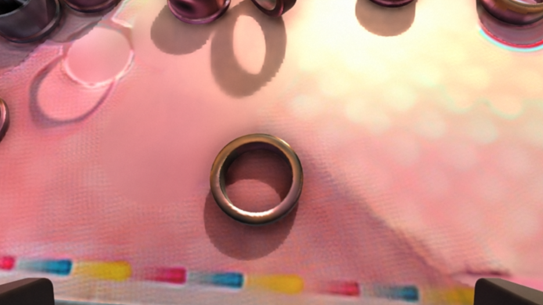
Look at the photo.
> Is the fingertip distance to the dark spoked hub at (33, 14) shorter than 200 millimetres? Yes or no?
Yes.
> Is the fingertip distance to the loose ring at (226, 155) shorter than 100 millimetres? Yes or no?
Yes.
> Is the fingertip distance to the ring at (281, 2) shorter than 200 millimetres? Yes or no?
Yes.
